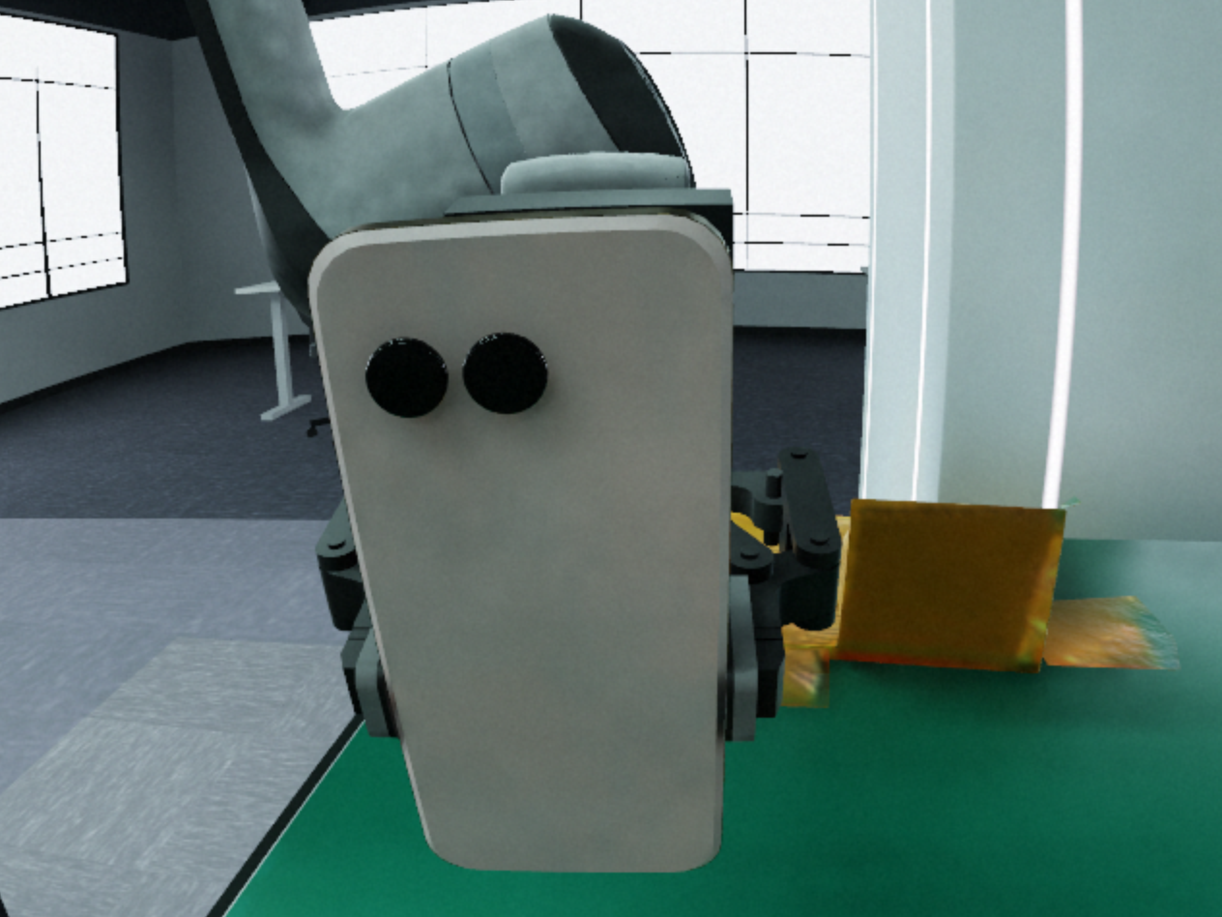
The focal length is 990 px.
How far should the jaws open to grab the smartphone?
7.4 centimeters wide.

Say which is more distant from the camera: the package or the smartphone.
The package is the more distant one.

